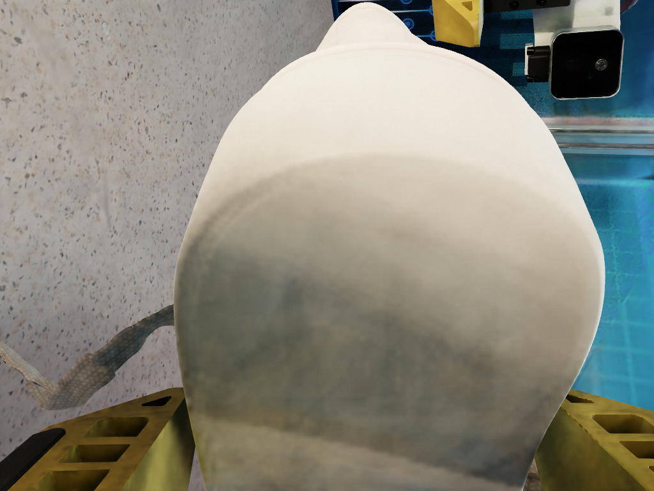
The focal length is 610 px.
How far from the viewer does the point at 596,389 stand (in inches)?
24.34

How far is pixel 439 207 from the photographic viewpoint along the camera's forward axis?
3.56 inches

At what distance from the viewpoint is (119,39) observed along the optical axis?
38.1cm

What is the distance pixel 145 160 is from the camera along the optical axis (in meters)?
0.42

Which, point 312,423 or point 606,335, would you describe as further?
point 606,335

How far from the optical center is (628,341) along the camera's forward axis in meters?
0.65

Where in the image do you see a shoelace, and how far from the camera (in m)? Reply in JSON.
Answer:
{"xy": [128, 339], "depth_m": 0.203}

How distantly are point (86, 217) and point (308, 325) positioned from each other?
29.0cm

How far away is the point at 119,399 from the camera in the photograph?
1.329 ft

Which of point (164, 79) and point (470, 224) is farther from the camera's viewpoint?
point (164, 79)

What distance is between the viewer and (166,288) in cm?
45.3

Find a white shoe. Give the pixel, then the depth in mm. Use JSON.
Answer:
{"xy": [356, 303], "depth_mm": 105}

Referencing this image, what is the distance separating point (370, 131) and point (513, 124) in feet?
0.09

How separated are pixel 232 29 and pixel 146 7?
131mm

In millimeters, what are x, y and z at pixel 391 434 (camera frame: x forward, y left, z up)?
(133, -14, -41)

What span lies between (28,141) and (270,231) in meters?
0.27

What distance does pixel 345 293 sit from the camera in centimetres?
10.3

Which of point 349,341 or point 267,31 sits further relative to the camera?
point 267,31

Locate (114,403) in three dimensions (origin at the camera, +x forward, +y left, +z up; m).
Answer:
(0.400, 0.140, -0.104)
